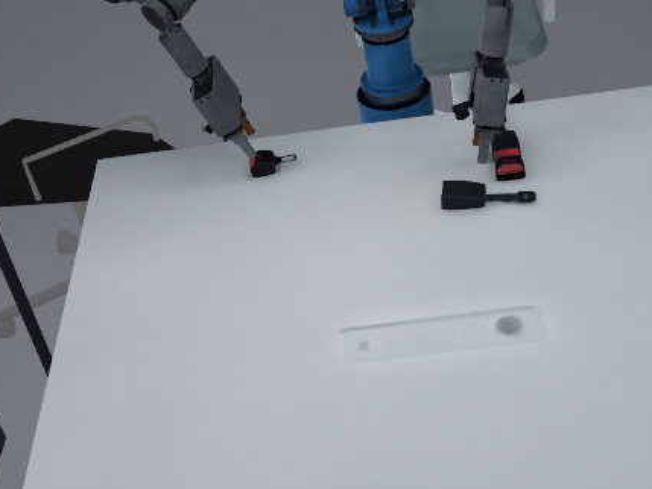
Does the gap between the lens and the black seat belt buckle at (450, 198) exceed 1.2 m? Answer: Yes.
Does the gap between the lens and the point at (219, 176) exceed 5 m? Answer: No.
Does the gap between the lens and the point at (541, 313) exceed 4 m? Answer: No.
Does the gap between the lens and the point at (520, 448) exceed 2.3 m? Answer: No.
